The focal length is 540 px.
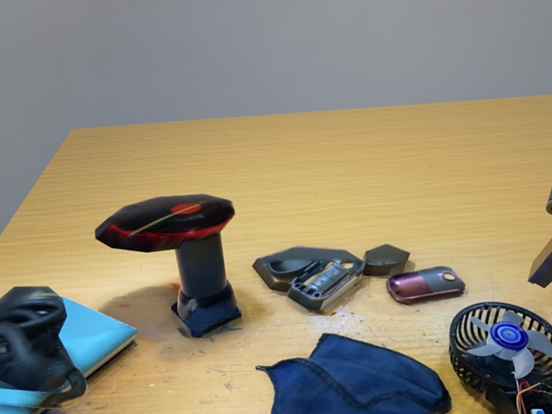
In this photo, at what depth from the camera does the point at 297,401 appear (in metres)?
0.37

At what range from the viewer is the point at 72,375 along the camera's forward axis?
13.79 inches

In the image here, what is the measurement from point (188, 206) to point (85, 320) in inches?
4.97

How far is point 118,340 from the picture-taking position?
405mm

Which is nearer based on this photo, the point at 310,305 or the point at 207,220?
the point at 207,220

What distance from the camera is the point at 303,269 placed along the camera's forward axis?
0.47 meters

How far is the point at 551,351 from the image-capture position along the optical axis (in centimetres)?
36.0

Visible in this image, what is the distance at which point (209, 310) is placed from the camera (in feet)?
1.40

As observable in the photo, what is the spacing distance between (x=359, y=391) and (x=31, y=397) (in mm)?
213

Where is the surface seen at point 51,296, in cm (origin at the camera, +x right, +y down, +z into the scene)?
(-16.4, 6.6, 39.4)

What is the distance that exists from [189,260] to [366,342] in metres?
0.15

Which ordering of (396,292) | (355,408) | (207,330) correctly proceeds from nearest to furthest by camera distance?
(355,408), (207,330), (396,292)

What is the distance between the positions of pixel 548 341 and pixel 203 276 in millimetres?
246

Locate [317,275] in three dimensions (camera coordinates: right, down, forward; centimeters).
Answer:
(3.5, 5.8, 46.0)

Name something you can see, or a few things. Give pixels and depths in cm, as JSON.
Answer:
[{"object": "dark grey pentagonal block", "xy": [392, 264], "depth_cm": 47.5}, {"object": "black handheld fan", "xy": [494, 361], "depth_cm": 37.3}, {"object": "dark blue cloth", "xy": [334, 403], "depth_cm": 36.1}]

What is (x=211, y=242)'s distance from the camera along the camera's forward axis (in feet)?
1.32

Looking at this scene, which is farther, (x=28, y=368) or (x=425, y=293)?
(x=425, y=293)

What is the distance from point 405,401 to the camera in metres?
0.36
